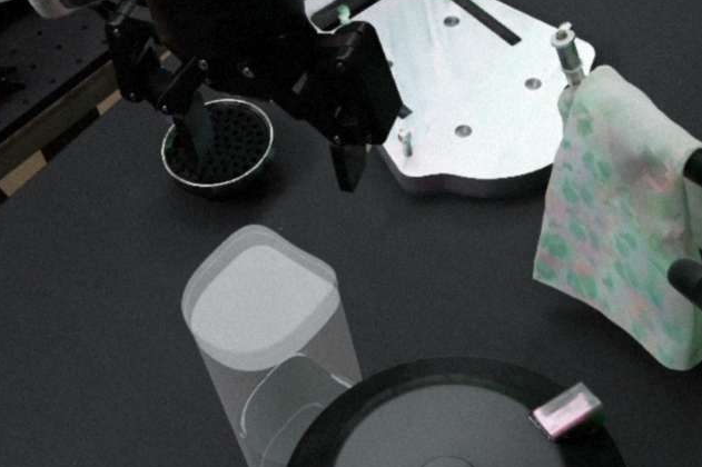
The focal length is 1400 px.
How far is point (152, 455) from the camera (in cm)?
96.9
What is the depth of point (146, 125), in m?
1.174
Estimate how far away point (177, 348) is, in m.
1.022
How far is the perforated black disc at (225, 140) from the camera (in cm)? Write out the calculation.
Actual size ≈ 8.4 cm
Opposite edges: (175, 174), (262, 116)
Apparent size = √((262 - 175)² + (174 - 116)²) = 105 px
Distance = focal length · actual size / apparent size = 1400 · 8.4 / 105 = 112.0 cm
